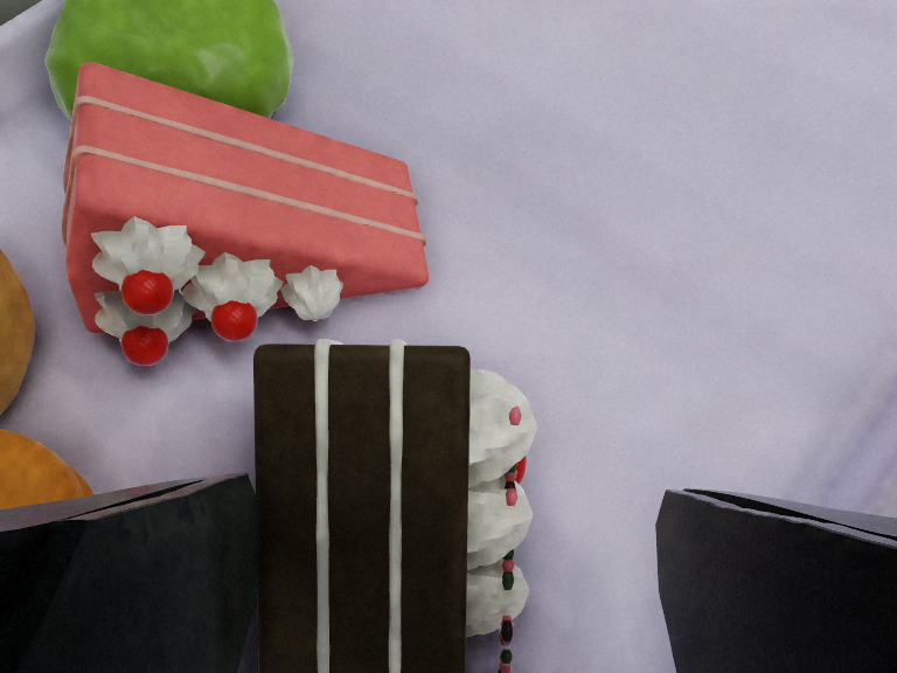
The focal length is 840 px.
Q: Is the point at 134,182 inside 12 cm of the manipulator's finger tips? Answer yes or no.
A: yes
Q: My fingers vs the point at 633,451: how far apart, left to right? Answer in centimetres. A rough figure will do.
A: right: 4 cm
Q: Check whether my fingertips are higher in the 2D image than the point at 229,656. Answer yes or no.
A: yes
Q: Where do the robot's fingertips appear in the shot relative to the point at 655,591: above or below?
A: above
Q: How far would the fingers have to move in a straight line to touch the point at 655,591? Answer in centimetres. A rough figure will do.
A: 6 cm
